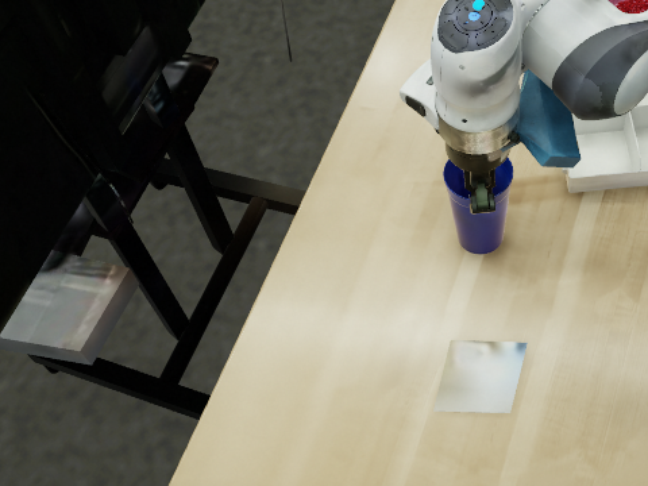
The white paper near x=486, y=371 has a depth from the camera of 1.198 meters.
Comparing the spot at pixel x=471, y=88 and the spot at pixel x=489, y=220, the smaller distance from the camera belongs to the spot at pixel x=471, y=88.
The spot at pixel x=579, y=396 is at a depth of 1.164 meters.
